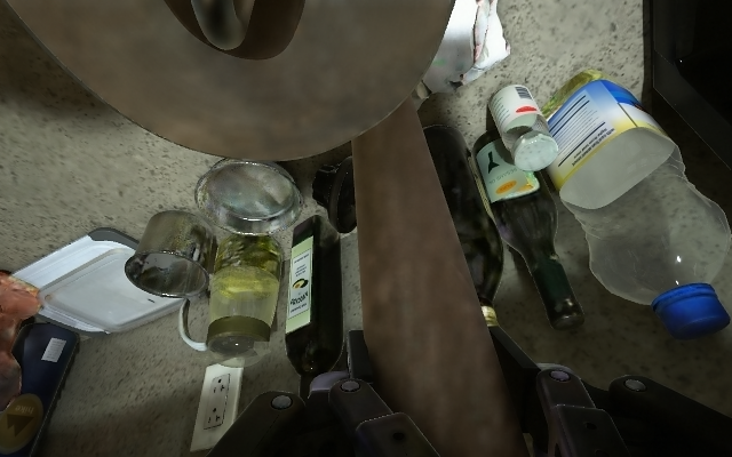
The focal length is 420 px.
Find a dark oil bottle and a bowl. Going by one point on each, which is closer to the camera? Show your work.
Dark oil bottle: pixel (319, 319), depth ≈ 49.2 cm
Bowl: pixel (221, 189), depth ≈ 54.4 cm
Depths: 49.2 < 54.4
Closer: dark oil bottle
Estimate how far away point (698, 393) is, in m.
0.340
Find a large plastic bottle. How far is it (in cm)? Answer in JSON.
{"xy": [617, 155], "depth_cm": 37.8}
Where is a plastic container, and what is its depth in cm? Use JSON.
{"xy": [46, 274], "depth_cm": 65.4}
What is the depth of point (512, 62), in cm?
44.0
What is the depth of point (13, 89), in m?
0.430
